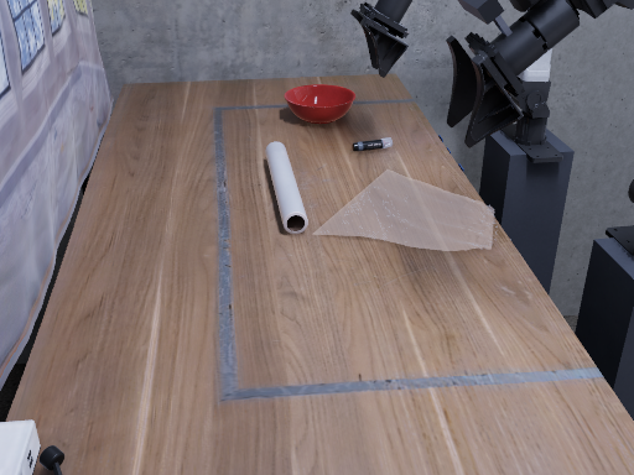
Question: From where this photo was taken, how far away is the clear plastic sheet at (438, 223) (mm)?
Answer: 1266

Question: How much depth separates the spot at pixel (437, 299) from the red dish at (299, 100) (mm)?
Answer: 688

Question: What's the range from the camera to the spot at pixel (42, 5) (mm)?
Answer: 1167

Question: Give me the direct distance from the red dish at (299, 100) to the clear plastic sheet at (438, 223). Use mm.
Answer: 629

Question: What is the depth value of the spot at pixel (196, 290) (mm)?
Answer: 1098

Question: What depth does the camera see the spot at pixel (195, 99) at (mm)?
Answer: 1853

Question: what is distance of the spot at pixel (45, 334) to the camera
Use mm.
Answer: 1002

Question: Need depth of the spot at pixel (121, 333) from the camera. Use mm.
Answer: 1004

